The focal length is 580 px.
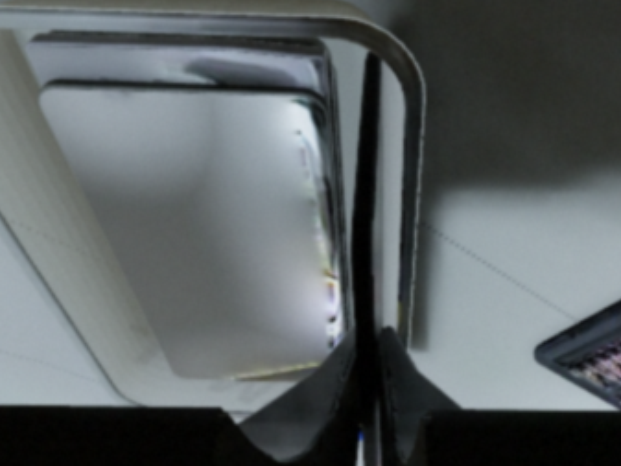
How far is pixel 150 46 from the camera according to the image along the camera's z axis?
14.7cm

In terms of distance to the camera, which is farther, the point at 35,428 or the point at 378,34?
the point at 378,34

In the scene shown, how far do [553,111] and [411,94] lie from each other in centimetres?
6.2

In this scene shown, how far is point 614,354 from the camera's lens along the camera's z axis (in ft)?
0.774

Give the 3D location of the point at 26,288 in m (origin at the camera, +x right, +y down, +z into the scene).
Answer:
(-0.114, 0.023, 0.260)

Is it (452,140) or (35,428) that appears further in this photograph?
(452,140)

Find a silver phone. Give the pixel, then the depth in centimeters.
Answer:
[170,67], 14.9 centimeters

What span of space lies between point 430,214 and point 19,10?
0.423ft

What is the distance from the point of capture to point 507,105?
0.548 feet

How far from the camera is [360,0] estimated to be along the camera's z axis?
15.2cm

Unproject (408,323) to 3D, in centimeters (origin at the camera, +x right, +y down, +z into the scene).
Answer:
(3.3, 3.0, 18.9)

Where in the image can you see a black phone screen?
[365,266]

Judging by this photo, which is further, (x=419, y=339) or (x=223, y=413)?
(x=419, y=339)

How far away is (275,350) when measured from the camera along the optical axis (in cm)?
22.7

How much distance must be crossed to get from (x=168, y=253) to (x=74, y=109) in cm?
5.3

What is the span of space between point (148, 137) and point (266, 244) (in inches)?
1.83

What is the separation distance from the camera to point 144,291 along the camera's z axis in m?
0.209

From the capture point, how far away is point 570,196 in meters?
0.188

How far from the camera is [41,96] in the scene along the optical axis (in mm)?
156
